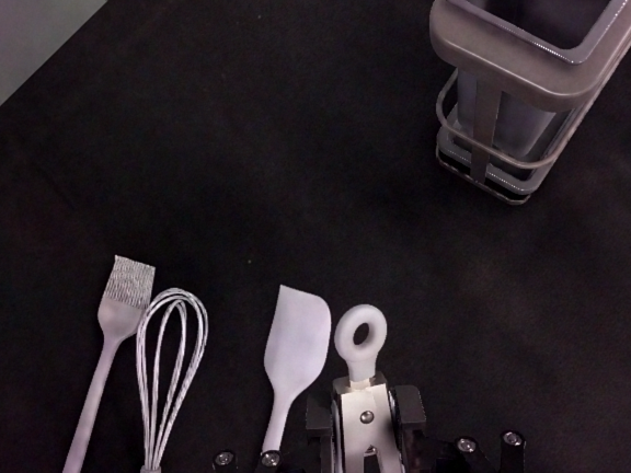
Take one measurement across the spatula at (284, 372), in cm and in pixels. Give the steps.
True size ≈ 3.4 cm
Opposite edges: (265, 368), (315, 379)
Apparent size = √((315 − 265)² + (379 − 368)²) = 51 px
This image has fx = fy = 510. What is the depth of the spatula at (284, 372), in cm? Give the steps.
Distance = focal length × true size / apparent size = 510 × 3.4 / 51 = 34.0 cm
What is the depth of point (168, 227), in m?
0.365
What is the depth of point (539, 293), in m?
0.302
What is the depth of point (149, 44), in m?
0.389
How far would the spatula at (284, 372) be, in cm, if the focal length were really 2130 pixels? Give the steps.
Distance = focal length × true size / apparent size = 2130 × 3.4 / 51 = 142.0 cm
